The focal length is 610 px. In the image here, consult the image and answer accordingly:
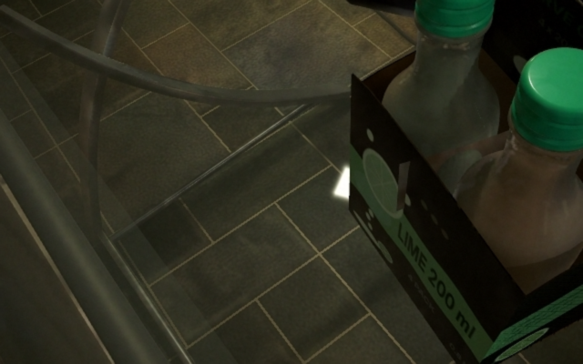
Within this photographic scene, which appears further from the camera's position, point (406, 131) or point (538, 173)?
point (406, 131)

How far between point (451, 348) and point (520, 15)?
15.5cm

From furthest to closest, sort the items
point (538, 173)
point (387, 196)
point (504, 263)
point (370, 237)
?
point (370, 237), point (387, 196), point (504, 263), point (538, 173)

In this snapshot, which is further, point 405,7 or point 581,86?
point 405,7

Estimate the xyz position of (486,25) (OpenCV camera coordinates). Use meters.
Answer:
(0.065, -0.053, 0.203)

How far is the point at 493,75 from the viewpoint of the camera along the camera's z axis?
24.8cm

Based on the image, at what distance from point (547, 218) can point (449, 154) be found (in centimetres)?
4.9

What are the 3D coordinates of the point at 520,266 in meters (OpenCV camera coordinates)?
(0.079, 0.029, 0.209)

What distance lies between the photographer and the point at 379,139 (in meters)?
0.25

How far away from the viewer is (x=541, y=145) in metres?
0.17

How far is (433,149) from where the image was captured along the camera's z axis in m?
0.24

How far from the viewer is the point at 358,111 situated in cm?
26.4

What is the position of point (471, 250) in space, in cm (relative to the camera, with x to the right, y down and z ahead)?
(6.4, 2.4, 21.5)

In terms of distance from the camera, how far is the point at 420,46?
0.22m

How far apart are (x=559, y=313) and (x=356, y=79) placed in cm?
13.0

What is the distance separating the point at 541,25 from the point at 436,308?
13.5 centimetres

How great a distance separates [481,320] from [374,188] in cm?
8.0

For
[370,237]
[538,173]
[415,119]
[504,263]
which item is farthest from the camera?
[370,237]

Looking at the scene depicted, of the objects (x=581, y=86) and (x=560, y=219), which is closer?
(x=581, y=86)

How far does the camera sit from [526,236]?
202mm

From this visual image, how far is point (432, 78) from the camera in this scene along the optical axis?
0.22 m

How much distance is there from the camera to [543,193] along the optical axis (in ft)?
0.63

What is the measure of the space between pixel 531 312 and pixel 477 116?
0.248 feet
